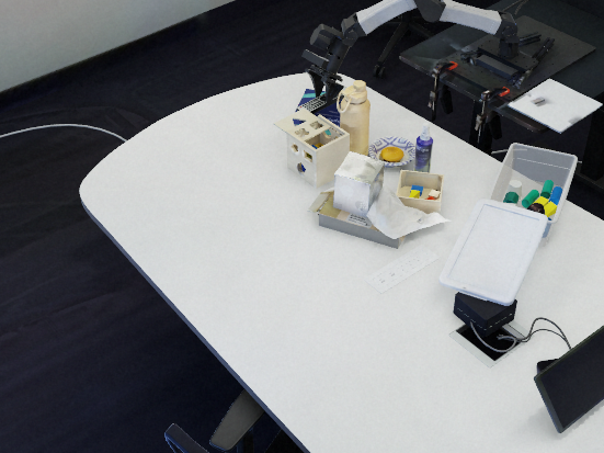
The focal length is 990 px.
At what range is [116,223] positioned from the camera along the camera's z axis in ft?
9.581

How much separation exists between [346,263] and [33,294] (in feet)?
4.998

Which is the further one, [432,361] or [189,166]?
[189,166]

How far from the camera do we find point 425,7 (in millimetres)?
3040

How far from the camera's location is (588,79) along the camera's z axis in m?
3.204

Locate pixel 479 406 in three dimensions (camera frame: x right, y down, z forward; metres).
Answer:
(0.428, 0.433, 2.393)

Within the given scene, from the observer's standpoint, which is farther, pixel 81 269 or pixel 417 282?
pixel 81 269

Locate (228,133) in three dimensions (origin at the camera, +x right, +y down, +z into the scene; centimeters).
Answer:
(-24.2, -30.7, 325.7)

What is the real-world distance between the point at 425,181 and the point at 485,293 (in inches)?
21.38

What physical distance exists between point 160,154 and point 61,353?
0.876 meters

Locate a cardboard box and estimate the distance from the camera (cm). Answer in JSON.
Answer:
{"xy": [359, 228], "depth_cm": 283.5}

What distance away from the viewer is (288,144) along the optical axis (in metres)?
3.040

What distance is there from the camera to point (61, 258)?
12.843ft

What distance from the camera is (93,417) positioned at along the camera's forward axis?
130.61 inches

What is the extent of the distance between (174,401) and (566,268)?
1400 millimetres

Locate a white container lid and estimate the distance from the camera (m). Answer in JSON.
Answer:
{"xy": [486, 237], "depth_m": 2.701}

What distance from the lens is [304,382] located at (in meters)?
2.455

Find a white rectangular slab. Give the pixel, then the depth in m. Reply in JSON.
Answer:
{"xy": [566, 106], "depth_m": 3.078}

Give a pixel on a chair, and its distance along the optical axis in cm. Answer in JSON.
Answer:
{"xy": [230, 438], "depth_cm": 240.2}

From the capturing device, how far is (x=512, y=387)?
7.991ft

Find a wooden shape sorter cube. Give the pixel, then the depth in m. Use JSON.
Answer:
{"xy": [339, 150], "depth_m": 3.011}

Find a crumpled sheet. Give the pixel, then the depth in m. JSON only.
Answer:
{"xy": [390, 216], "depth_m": 2.830}

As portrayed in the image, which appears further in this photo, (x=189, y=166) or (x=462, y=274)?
(x=189, y=166)
